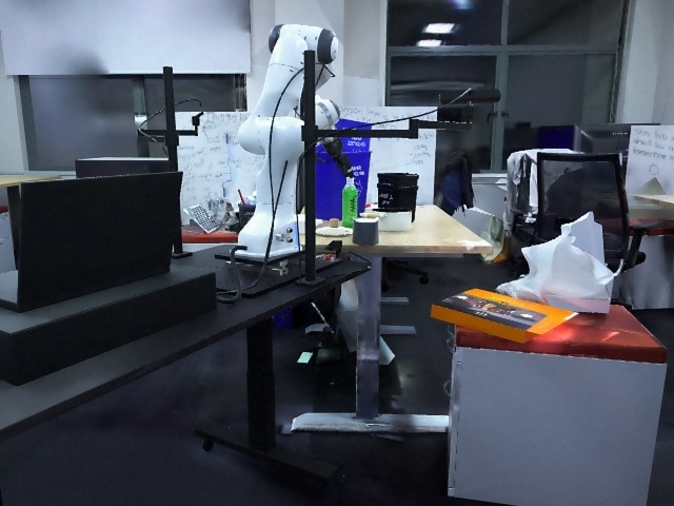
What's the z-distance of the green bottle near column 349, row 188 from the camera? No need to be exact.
about 2.2m
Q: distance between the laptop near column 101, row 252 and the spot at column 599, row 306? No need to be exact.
about 1.4m
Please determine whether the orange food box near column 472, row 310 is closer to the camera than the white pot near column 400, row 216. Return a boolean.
true
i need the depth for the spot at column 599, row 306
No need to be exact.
about 1.6m
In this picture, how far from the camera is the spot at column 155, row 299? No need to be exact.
about 1.1m
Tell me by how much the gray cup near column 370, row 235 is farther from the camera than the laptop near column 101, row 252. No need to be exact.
about 0.8m
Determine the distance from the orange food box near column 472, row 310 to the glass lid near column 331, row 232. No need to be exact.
about 0.6m
